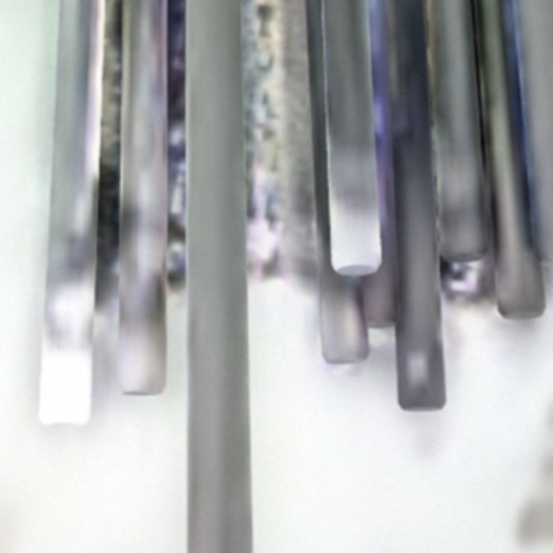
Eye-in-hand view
excess range of the spot at pixel (61, 462) relative to the steel rod at pixel (211, 173) - 2.3 cm
depth at the spot at pixel (196, 99) - 10.1 cm
estimated depth of the spot at pixel (48, 508) - 11.8 cm
the spot at pixel (129, 285) z distance from camera - 12.2 cm
camera range to the spot at pixel (491, 211) - 13.2 cm
the spot at pixel (64, 376) range from camera - 11.6 cm
the spot at pixel (525, 166) camera range - 13.1 cm
